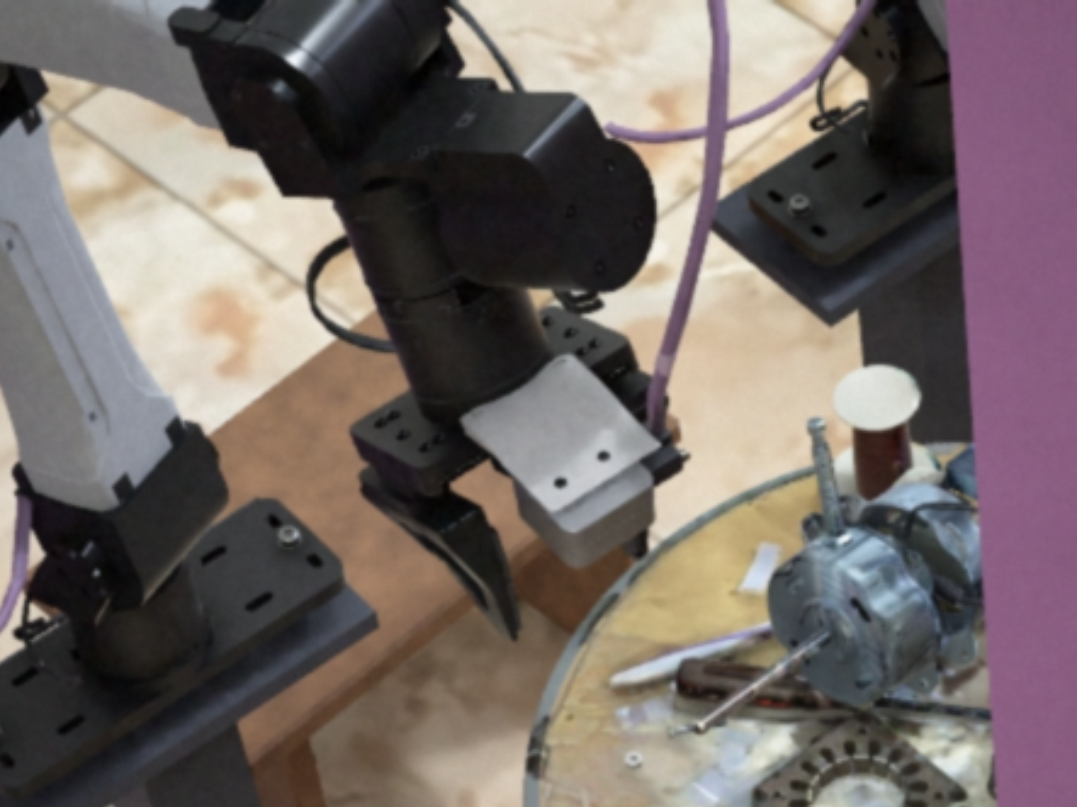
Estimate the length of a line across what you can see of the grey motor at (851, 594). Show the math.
True size ~ 10.1 cm
Edges: (778, 566), (977, 642)
Apparent size = sqrt((977 - 778)**2 + (642 - 566)**2) = 213 px
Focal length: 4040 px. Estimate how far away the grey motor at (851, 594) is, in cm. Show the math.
Depth = focal length * true size / apparent size = 4040 * 10.1 / 213 = 191.6 cm
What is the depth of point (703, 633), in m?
1.939
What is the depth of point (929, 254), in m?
2.091
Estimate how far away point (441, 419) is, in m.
1.561
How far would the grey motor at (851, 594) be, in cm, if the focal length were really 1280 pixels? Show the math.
Depth = focal length * true size / apparent size = 1280 * 10.1 / 213 = 60.7 cm
